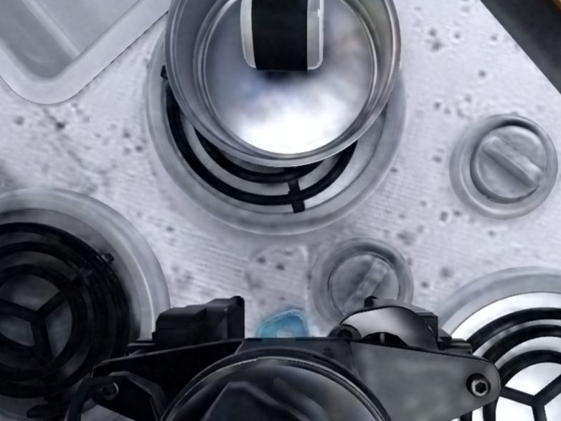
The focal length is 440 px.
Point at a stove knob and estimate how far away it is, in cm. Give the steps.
Pixel: (515, 164)
Edge pixels: (469, 163), (548, 163)
Size in the image = 548 - 469 = 79 px
Physical size ~ 3.7 cm
Distance from the camera = focal length * physical size / size in the image = 440 * 3.7 / 79 = 20.6 cm
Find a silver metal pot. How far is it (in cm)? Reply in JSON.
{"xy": [214, 81], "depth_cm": 21.1}
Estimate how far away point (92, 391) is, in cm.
7.7
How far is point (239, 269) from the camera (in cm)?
23.7
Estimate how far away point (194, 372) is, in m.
0.11
